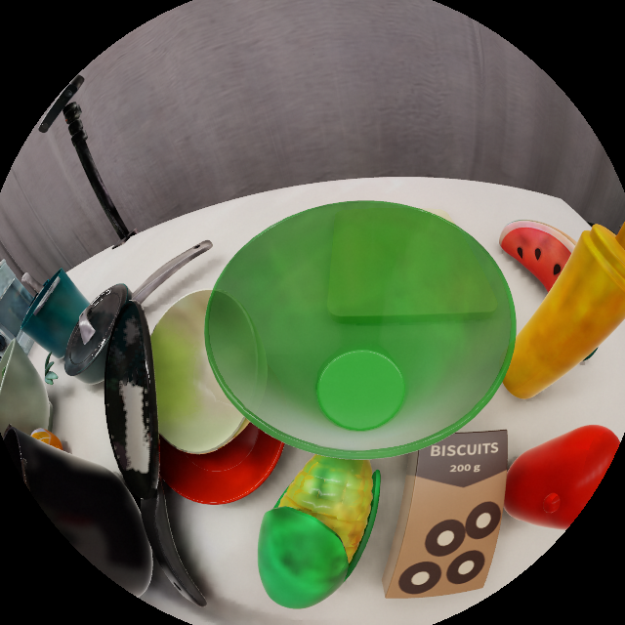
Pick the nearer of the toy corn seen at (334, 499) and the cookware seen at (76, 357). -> toy corn
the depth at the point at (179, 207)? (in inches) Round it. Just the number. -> 22
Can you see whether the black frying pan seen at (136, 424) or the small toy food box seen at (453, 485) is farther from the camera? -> black frying pan
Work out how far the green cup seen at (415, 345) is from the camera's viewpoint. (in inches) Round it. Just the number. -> 4
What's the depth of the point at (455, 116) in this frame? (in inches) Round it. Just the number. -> 13
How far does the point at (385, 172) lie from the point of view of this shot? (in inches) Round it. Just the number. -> 18
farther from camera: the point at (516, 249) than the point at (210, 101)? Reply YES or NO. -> NO.
